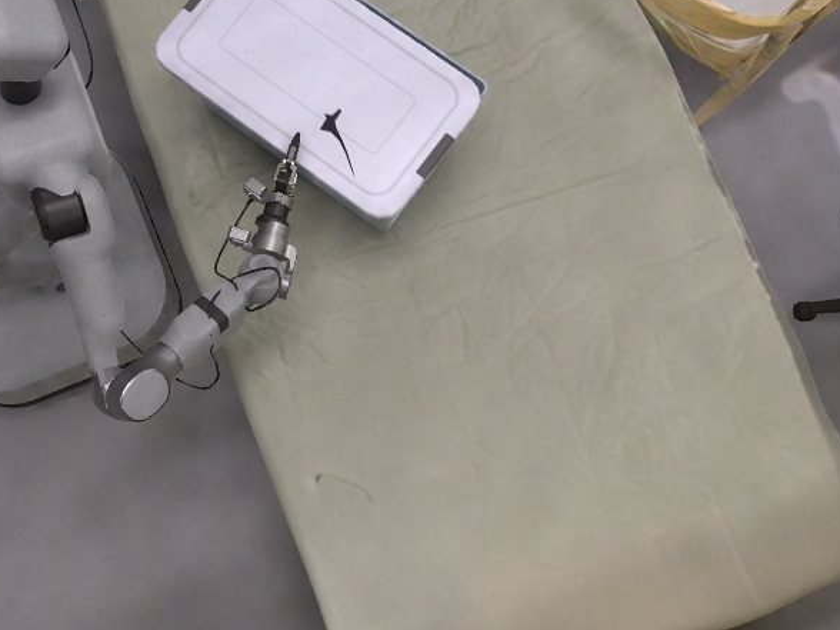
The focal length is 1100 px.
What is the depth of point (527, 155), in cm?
256.2
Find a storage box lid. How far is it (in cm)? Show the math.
Location: (390, 115)
Edge pixels: (267, 144), (366, 7)
Size in the image = sqrt((366 - 267)^2 + (144 - 7)^2) = 169 px
True size: about 35.3 cm
Distance from the camera = focal length * true size / size in the image = 1100 * 35.3 / 169 = 229.8 cm
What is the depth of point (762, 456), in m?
2.400
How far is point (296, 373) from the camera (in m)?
2.468
